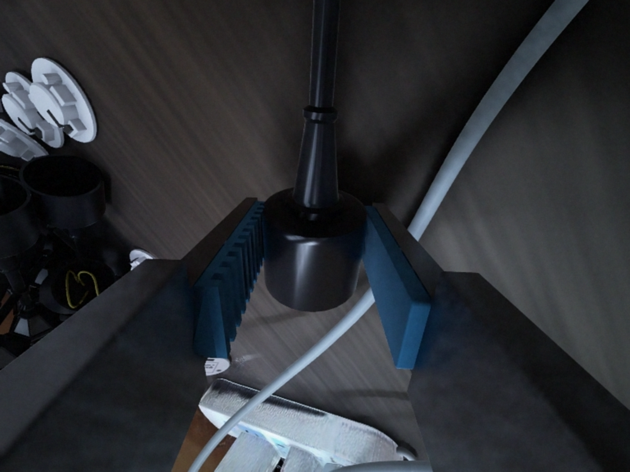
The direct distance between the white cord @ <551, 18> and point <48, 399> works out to 9.2 cm.
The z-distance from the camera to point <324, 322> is 15.0 cm.
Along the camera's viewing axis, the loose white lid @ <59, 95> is 12.4 cm out.
